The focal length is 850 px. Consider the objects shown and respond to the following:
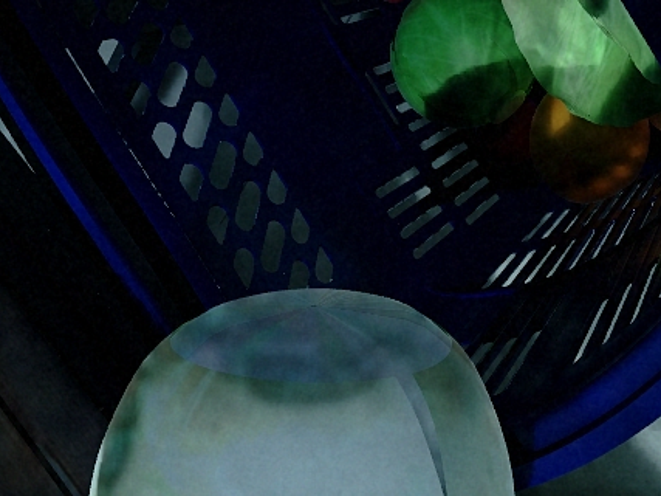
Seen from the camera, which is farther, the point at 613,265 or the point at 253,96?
the point at 253,96

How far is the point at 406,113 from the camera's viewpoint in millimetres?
599

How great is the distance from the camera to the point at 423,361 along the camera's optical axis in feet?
0.383

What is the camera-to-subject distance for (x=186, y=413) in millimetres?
109

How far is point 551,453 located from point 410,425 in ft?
0.760

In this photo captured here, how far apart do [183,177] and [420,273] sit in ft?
1.430

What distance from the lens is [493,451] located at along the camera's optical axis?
119 millimetres

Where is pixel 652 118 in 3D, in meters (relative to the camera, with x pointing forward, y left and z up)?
(0.541, -0.207, 0.083)

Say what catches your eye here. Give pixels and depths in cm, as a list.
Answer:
- blue basket (338, 177): 53.4 cm

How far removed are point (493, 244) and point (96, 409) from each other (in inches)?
11.41

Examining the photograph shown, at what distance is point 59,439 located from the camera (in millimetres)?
383

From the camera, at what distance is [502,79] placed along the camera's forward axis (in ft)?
1.787

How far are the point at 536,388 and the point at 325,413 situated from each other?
27.3 centimetres

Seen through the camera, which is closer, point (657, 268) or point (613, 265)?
point (657, 268)

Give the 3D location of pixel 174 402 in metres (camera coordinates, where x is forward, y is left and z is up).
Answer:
(0.111, 0.021, -0.020)

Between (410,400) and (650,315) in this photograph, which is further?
(650,315)

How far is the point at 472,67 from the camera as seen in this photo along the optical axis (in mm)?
537

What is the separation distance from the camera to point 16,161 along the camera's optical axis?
1.789 feet
